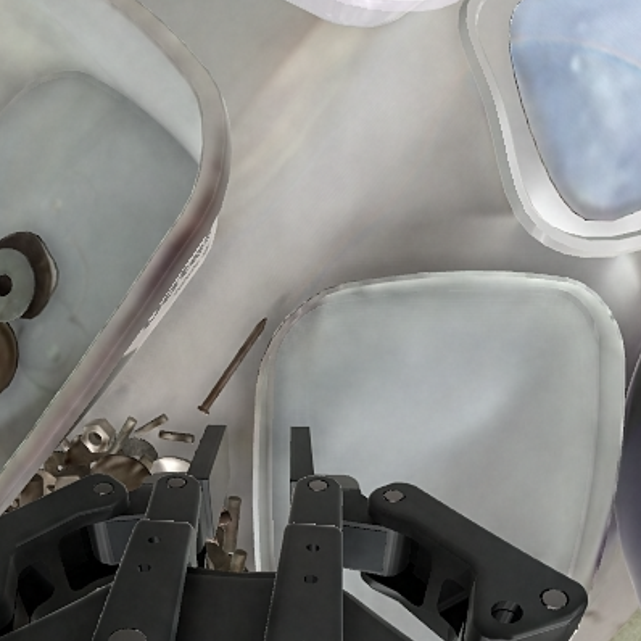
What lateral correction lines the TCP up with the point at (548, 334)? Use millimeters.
Right 115 millimeters.
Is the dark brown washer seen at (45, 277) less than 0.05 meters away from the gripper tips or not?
No.
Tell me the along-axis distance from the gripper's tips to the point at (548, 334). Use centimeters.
2.2 centimeters.
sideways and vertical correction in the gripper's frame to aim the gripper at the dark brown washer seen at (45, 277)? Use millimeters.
Left 78 millimeters, up 59 millimeters.
